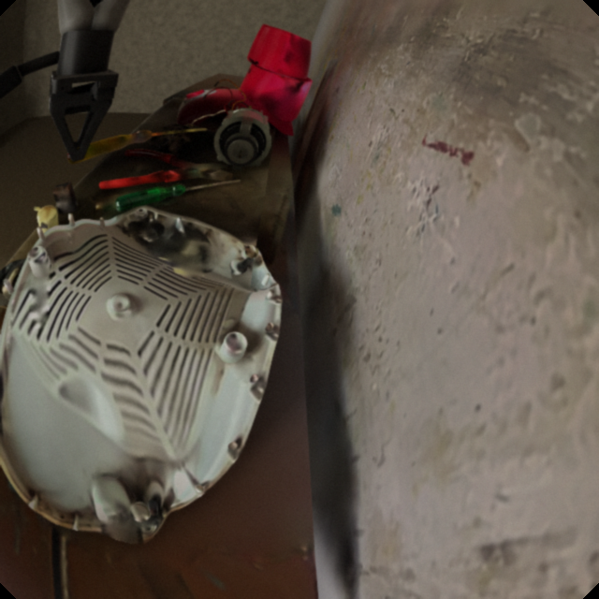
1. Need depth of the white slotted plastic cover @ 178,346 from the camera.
198 mm.
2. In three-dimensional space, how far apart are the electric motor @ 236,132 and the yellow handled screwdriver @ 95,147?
247 mm.
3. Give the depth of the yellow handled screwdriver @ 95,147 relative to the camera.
231 mm.
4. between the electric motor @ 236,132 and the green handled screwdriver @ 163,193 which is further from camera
The electric motor.
